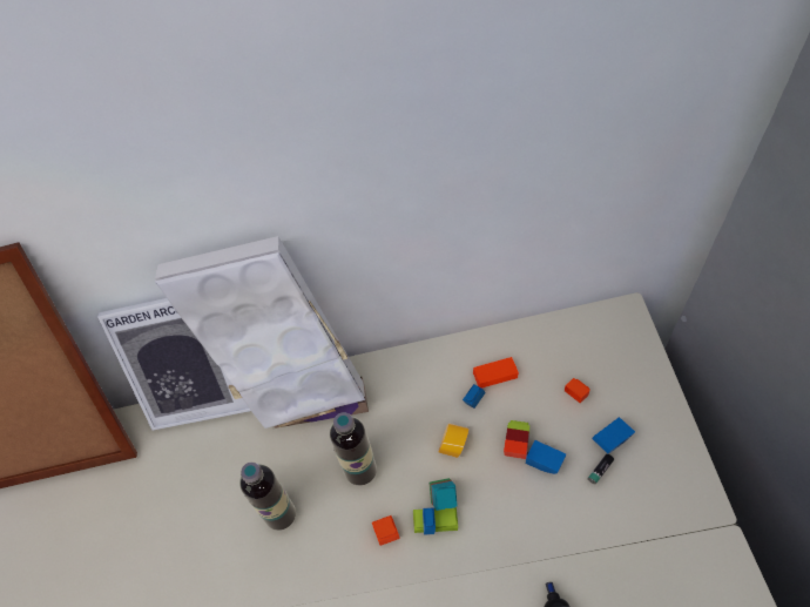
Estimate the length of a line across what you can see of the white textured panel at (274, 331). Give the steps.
True size ≈ 17.3 cm
Opposite edges: (218, 365), (318, 305)
Size in pixels = √((318 - 218)² + (365 - 305)²) = 117 px
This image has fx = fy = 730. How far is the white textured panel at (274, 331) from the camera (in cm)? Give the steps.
Depth = focal length · true size / size in pixels = 730 · 17.3 / 117 = 107.9 cm
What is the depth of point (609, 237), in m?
1.10
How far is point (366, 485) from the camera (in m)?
1.13
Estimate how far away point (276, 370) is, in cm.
108.9
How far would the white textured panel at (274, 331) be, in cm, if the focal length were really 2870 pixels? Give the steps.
Depth = focal length · true size / size in pixels = 2870 · 17.3 / 117 = 424.4 cm
